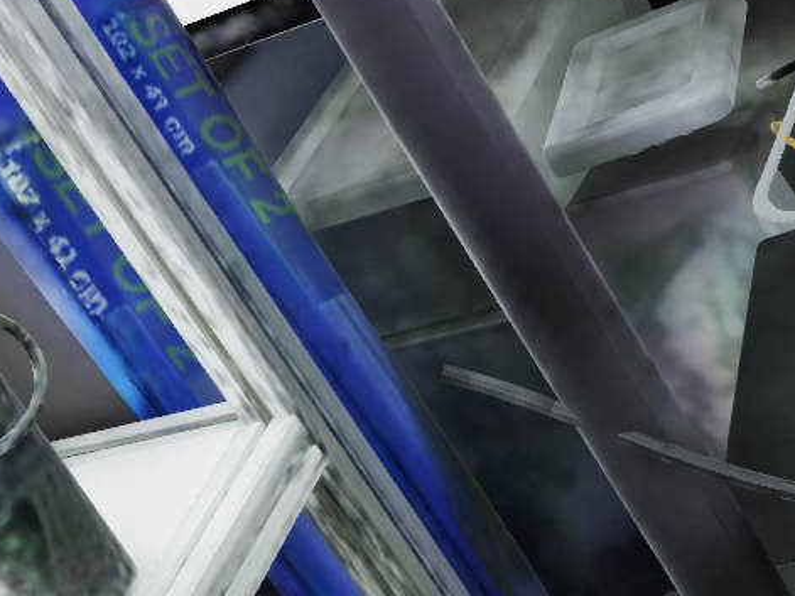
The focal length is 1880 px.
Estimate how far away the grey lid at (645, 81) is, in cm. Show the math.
Actual size ≈ 15.1 cm
Opposite edges: (552, 119), (742, 43)
Apparent size = √((742 - 552)² + (119 - 43)²) = 205 px
Depth = focal length · actual size / apparent size = 1880 · 15.1 / 205 = 138.5 cm
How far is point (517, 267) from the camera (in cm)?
52.5
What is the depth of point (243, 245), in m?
1.241
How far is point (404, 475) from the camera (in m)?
1.335
